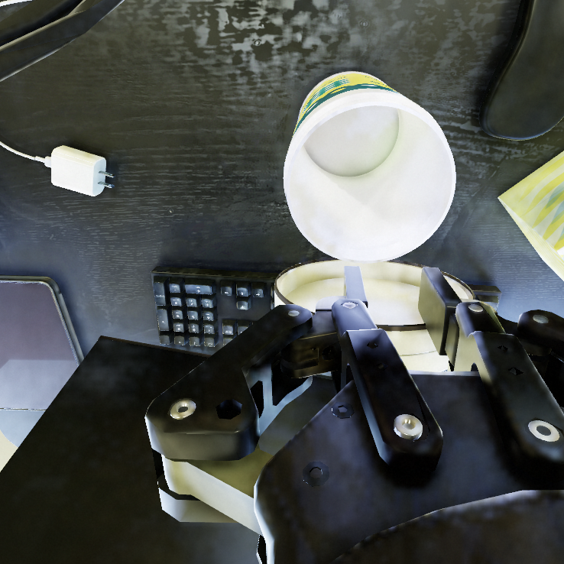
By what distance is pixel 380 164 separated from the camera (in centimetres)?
38.7

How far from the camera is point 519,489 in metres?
0.065

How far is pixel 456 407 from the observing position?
0.084 meters

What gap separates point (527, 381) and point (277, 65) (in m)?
0.365

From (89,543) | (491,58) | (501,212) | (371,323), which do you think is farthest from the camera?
(501,212)

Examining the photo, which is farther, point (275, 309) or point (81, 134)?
point (81, 134)

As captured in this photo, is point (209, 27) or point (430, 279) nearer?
point (430, 279)

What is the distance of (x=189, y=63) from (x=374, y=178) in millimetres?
216

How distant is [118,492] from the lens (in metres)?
0.333

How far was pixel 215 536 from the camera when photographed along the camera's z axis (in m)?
0.316

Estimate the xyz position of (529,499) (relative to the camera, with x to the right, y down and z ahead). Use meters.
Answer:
(0.026, 0.022, 0.038)

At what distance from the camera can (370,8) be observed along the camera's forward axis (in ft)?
1.038

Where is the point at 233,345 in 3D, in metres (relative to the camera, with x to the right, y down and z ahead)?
(-0.013, 0.017, 0.107)

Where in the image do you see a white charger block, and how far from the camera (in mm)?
[88,175], 409 mm

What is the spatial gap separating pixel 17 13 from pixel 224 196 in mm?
352

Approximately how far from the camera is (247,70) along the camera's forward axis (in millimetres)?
358

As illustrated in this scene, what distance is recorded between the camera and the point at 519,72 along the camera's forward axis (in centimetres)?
29.7

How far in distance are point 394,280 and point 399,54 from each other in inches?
9.32
